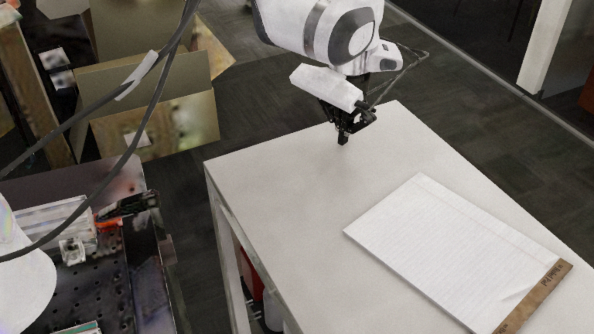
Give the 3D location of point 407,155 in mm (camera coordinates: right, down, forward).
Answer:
(221, -24, 1033)

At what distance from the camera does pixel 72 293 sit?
2.123ft

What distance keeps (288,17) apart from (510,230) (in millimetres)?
507

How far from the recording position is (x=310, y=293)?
2.595 feet

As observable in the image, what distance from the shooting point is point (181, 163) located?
2.62 metres

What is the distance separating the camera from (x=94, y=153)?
268.4 cm

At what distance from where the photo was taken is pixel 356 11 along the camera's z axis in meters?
0.77

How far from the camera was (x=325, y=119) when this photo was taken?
2.89m

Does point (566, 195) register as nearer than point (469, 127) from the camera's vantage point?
Yes

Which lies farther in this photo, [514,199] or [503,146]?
[503,146]

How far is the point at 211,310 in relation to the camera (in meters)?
1.98

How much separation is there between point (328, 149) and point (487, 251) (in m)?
0.36

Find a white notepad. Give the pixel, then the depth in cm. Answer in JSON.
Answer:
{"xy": [459, 249], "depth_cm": 84.4}

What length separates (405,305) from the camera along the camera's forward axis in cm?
77.4

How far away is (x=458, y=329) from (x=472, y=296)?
0.06 meters

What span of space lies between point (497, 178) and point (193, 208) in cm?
145.9

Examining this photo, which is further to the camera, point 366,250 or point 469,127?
point 469,127

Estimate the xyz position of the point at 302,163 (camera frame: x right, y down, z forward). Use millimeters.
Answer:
(11, -7, 1016)
